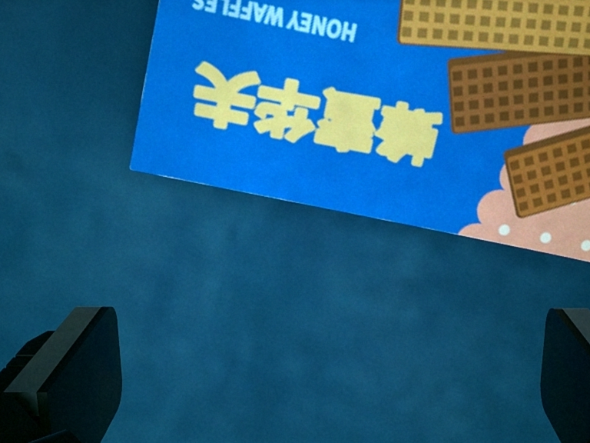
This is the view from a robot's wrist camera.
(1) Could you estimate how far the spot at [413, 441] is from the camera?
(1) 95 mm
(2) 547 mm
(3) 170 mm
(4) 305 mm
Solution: (4)
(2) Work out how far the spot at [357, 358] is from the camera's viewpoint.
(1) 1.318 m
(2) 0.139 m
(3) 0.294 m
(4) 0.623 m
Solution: (3)
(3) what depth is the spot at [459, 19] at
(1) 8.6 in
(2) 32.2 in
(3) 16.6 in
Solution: (1)
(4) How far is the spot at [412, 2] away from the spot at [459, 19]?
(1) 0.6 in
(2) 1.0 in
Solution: (1)
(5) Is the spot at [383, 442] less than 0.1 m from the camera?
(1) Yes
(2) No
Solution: (2)
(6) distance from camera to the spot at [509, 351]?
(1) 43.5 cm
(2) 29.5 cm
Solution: (2)
